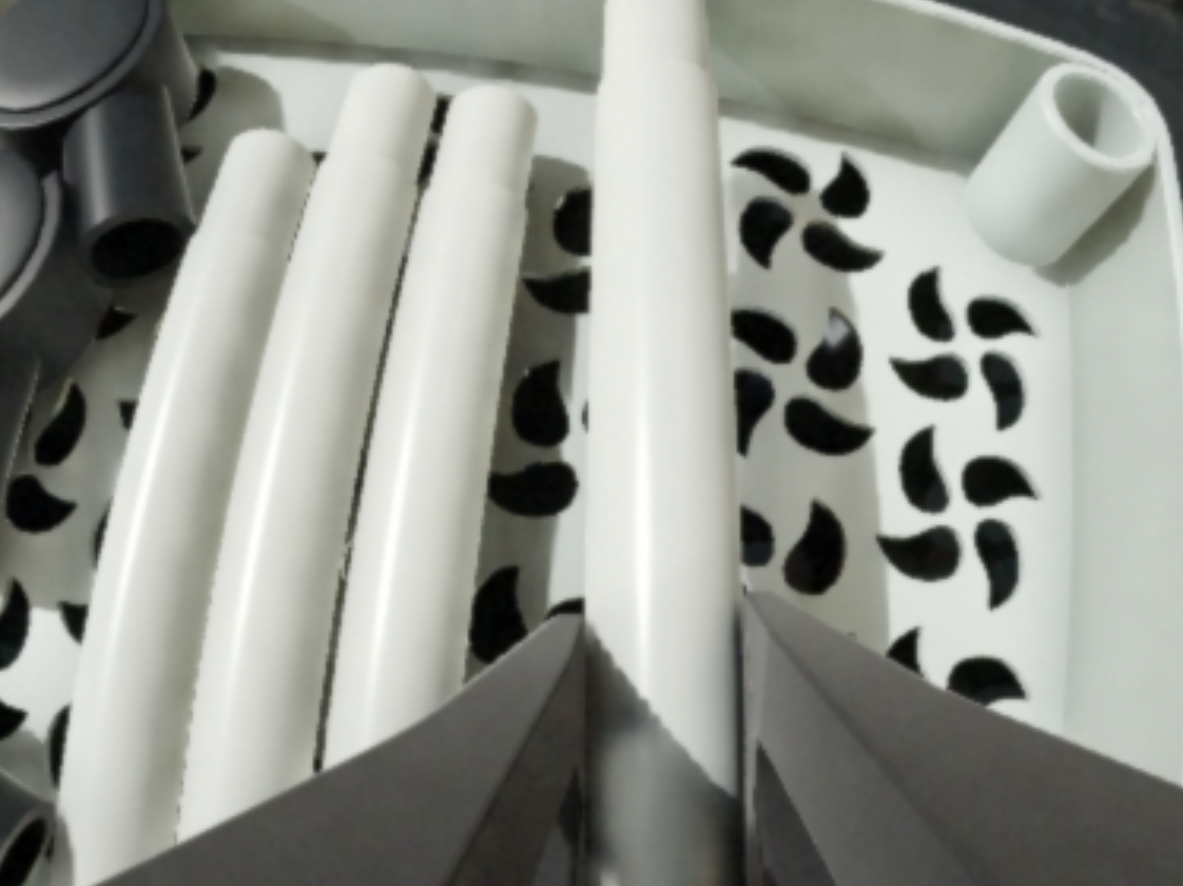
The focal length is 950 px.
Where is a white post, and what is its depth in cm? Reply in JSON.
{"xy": [656, 90], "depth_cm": 9.6}
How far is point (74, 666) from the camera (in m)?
0.11
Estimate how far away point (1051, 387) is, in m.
0.13
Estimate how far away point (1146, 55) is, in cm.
16.8
